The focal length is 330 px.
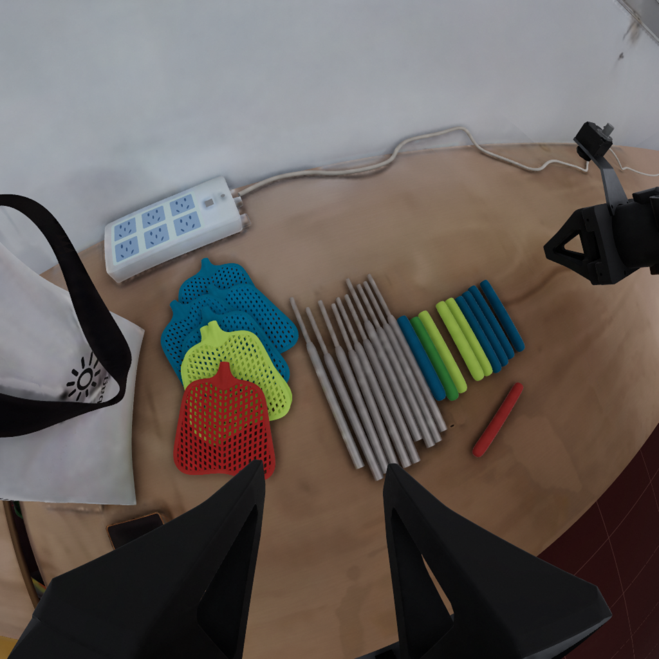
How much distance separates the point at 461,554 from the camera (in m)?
0.045

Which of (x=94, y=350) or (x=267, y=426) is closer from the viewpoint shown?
(x=94, y=350)

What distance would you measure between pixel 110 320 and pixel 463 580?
22.0 centimetres

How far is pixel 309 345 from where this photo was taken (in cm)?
34.2

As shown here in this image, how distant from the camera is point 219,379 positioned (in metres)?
0.312

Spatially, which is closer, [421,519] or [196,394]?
[421,519]

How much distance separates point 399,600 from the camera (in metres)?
0.067

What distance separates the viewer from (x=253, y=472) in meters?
0.084

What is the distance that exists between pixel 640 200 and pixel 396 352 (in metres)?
0.285

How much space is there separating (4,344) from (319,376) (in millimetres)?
275

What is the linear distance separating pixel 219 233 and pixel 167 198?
107 millimetres

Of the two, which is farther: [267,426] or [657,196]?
[267,426]

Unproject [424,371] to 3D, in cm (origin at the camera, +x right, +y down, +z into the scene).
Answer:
(10.1, 4.4, 33.4)

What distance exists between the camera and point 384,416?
31.6 cm

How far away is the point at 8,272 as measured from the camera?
11.3 centimetres

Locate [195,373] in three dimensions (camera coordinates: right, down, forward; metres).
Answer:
(-0.138, 0.046, 0.316)

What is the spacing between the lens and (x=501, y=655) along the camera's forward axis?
0.077 ft
